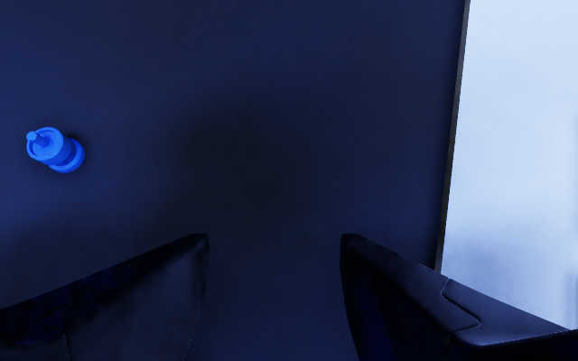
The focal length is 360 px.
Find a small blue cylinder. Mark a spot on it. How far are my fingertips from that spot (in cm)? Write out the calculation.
Where the fingertips would meet: pixel (274, 254), depth ≈ 9.3 cm
Small blue cylinder: pixel (64, 160), depth ≈ 14.1 cm
Forward = object depth − fingertip depth = 14.1 − 9.3 = 4.8 cm
Right of the fingertips ≈ -8.5 cm
Down from the fingertips ≈ -2.7 cm
Distance = √(forward² + right² + down²) = √(4.8² + (-8.5)² + (-2.7)²) = 10.1 cm
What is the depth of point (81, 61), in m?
0.16
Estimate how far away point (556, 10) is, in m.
0.16
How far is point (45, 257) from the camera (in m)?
0.14
